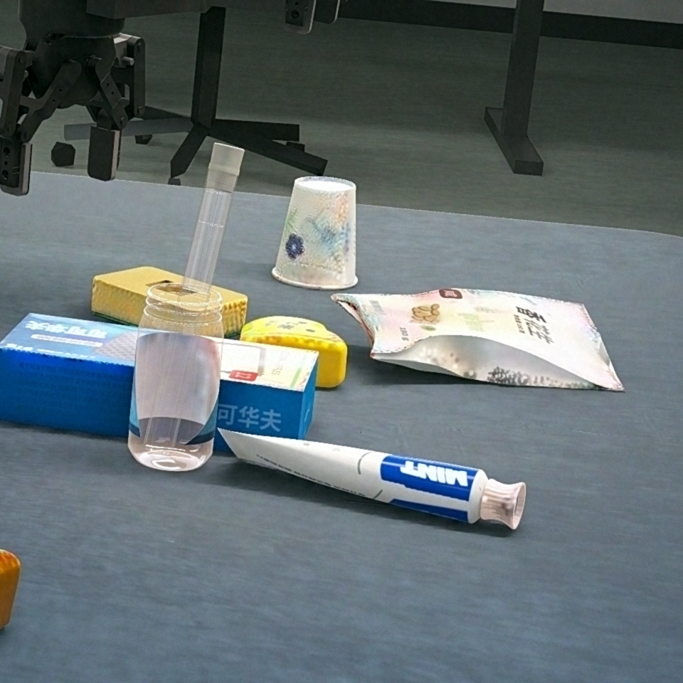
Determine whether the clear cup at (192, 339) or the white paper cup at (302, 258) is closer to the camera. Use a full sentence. The clear cup at (192, 339) and the white paper cup at (302, 258) differ in depth, and the closer of them is the clear cup.
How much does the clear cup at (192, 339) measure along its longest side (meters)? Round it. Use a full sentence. Along its longest axis, the clear cup at (192, 339) measures 0.1 m.
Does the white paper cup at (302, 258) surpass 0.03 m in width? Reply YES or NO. YES.
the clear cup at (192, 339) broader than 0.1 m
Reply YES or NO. NO.
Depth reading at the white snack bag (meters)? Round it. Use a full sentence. The white snack bag has a depth from the camera of 2.0 m.
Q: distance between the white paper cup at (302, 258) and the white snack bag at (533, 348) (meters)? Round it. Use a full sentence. The straight-line distance between the white paper cup at (302, 258) and the white snack bag at (533, 348) is 0.3 m.
